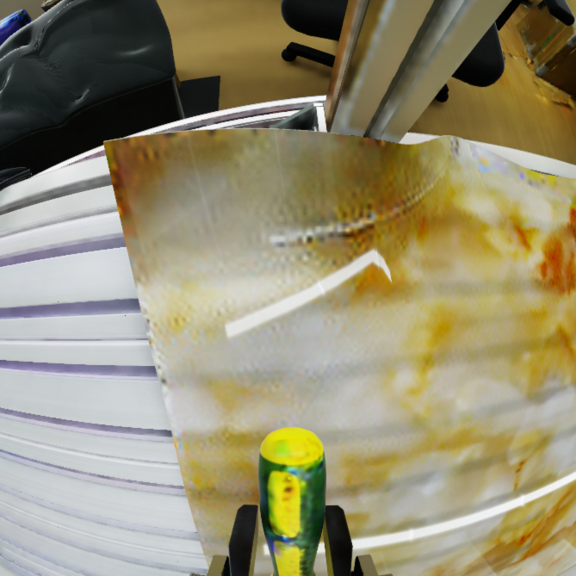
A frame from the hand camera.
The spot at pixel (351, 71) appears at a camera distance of 8.5 cm.
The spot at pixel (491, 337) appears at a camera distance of 16.6 cm.
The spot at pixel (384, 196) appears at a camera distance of 13.6 cm.
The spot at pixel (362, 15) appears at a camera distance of 7.2 cm.
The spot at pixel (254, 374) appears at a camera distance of 16.0 cm.
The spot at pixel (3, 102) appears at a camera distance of 30.6 cm.
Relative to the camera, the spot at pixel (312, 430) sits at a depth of 16.3 cm.
